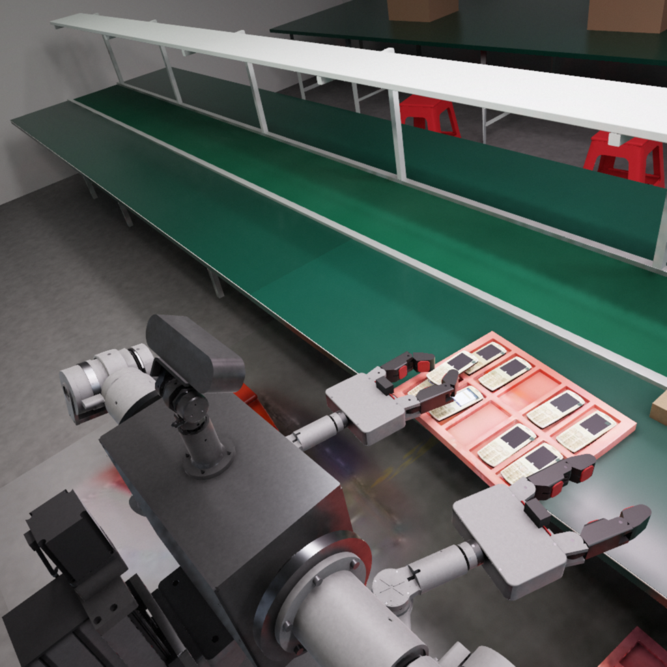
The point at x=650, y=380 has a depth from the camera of 1.39 metres.
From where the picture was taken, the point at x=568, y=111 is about 1.36 metres away.
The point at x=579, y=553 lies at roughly 0.96 metres from the camera.
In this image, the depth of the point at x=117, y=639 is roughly 0.68 metres.
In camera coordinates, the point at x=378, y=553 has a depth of 2.01 metres.
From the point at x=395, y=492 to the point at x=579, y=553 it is 1.26 metres.
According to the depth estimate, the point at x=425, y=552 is 1.99 metres from the camera.
